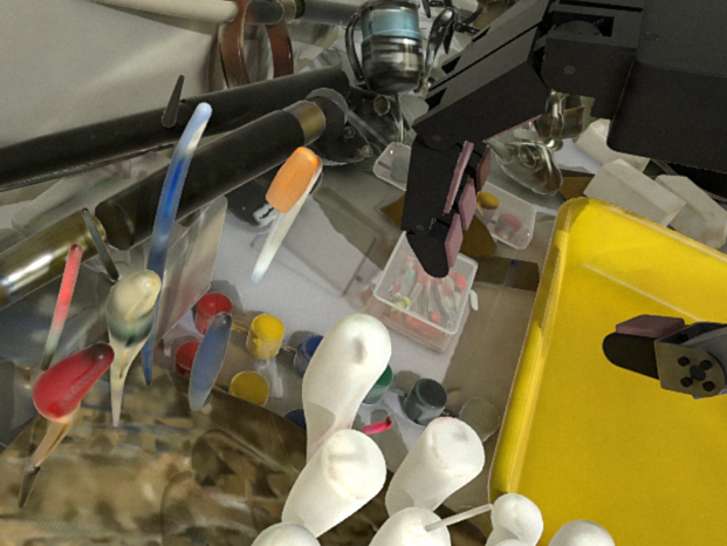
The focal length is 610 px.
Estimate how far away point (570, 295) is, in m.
0.415
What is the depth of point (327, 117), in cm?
34.7
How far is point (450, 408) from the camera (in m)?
0.326
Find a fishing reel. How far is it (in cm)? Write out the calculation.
Location: (367, 104)
Endpoints: (345, 48), (427, 80)
Size in the image = sqrt((427 - 345)**2 + (80 - 48)**2) = 88 px
Physical size ~ 7.0 cm
Distance from the camera = focal length * physical size / size in the image = 610 * 7.0 / 88 = 48.5 cm
